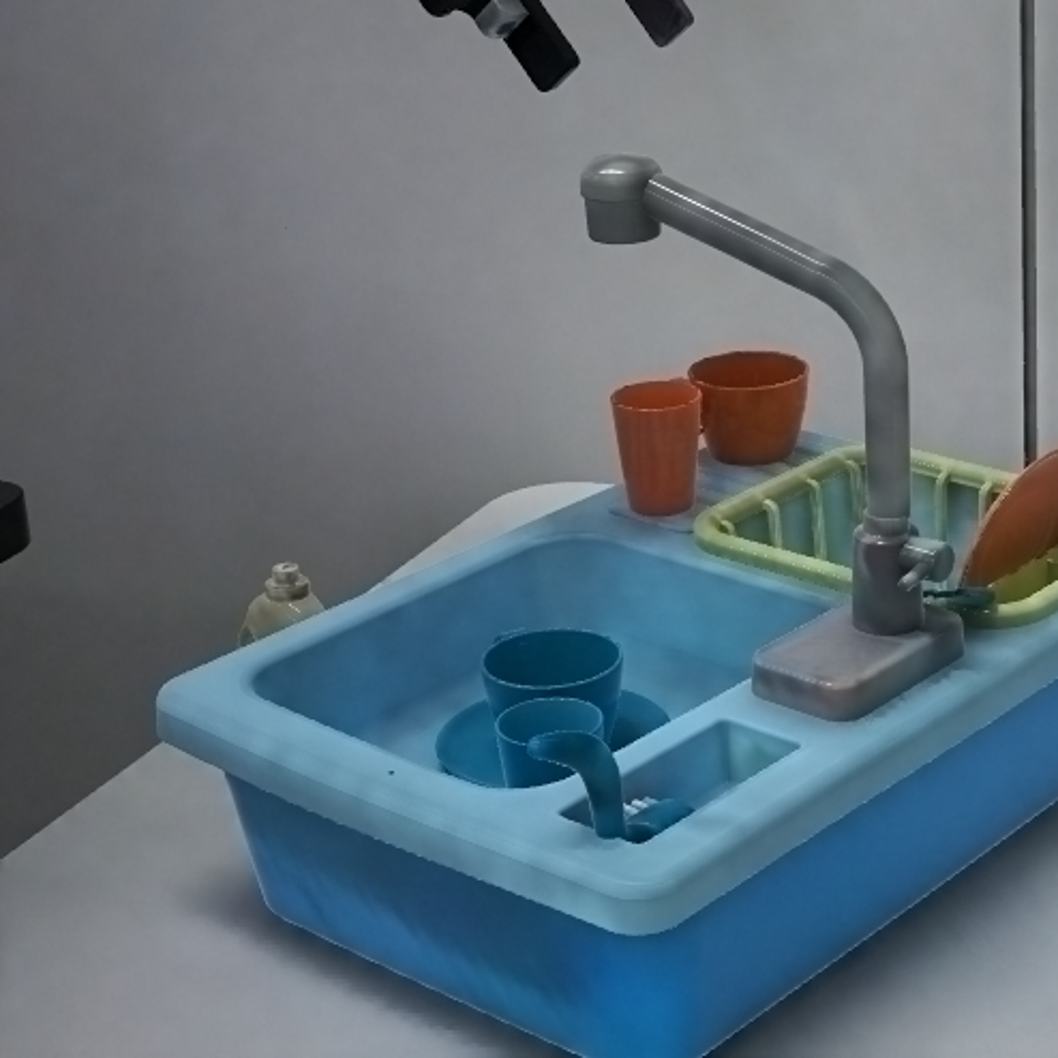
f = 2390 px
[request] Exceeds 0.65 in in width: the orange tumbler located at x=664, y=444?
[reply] Yes
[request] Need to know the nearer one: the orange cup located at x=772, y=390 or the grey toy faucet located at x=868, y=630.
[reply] grey toy faucet
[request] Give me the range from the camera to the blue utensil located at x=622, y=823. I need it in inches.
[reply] 32.0
